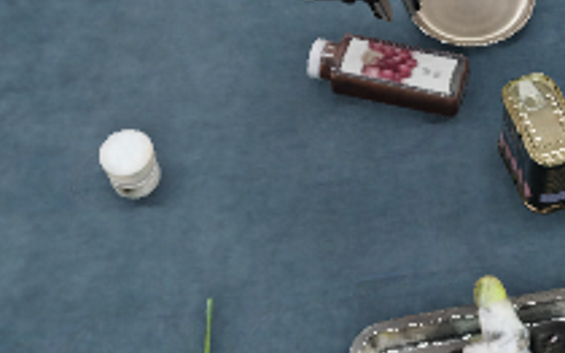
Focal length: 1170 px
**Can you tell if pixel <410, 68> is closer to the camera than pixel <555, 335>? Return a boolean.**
false

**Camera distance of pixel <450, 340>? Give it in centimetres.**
105.8 centimeters

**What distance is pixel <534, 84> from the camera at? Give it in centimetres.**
108.8 centimeters

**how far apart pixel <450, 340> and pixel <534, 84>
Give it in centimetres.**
25.0 centimeters

